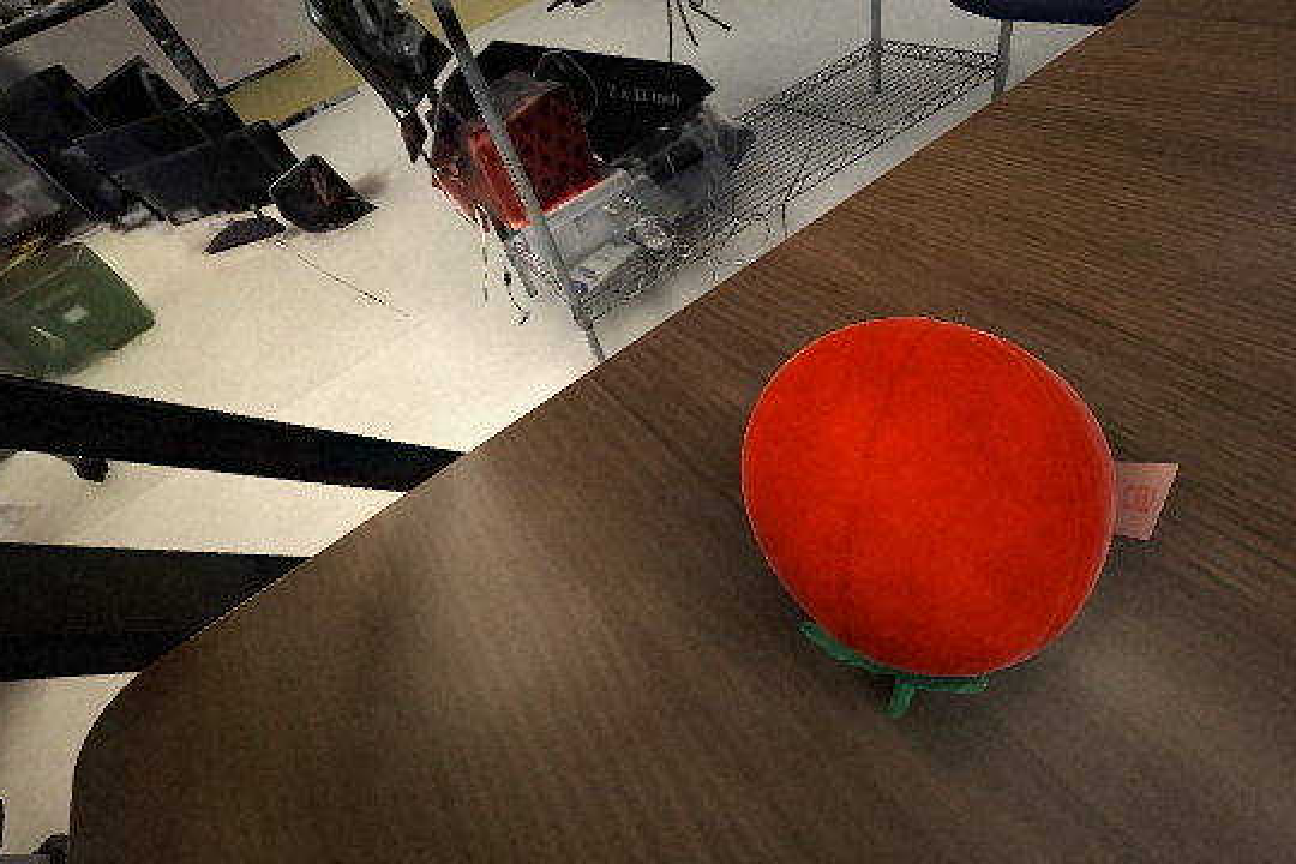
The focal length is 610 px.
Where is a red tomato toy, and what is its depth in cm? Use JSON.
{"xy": [872, 469], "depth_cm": 7.3}
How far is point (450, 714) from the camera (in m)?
0.117
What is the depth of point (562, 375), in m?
1.329
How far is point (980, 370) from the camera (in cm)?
7.5
